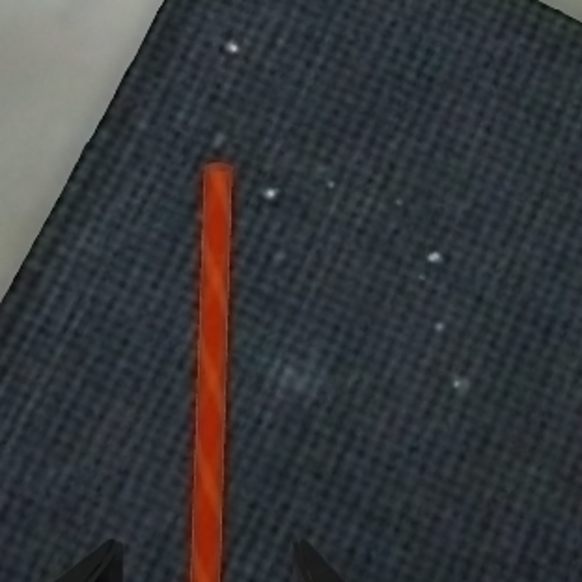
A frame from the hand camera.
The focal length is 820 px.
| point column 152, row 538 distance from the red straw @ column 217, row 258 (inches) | 3.2 |
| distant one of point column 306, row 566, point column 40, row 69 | point column 40, row 69 |
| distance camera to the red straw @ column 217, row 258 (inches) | 9.1 |
